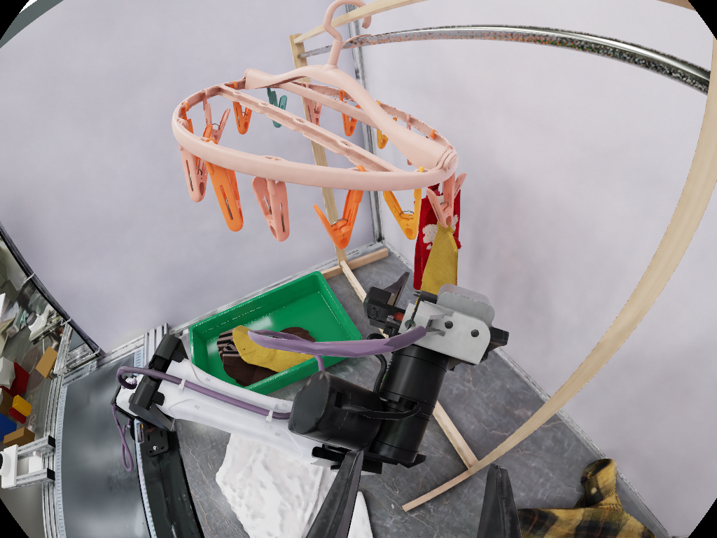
Depth comparison between the wooden rack at x=657, y=279 and point x=417, y=34: which is farther? point x=417, y=34
How far does the pink hanger at x=415, y=147 lie from the point of view of this shot in m? Leave out the unit. 0.250
So which is further, point x=342, y=390 or point x=401, y=260? point x=401, y=260
How far away does point x=227, y=346 sit from the point where this was shot in m? Leave out the unit. 0.636
Could you tell me how far apart point x=342, y=390 and the wooden rack at x=657, y=279 really are in m? Leave out the unit. 0.210
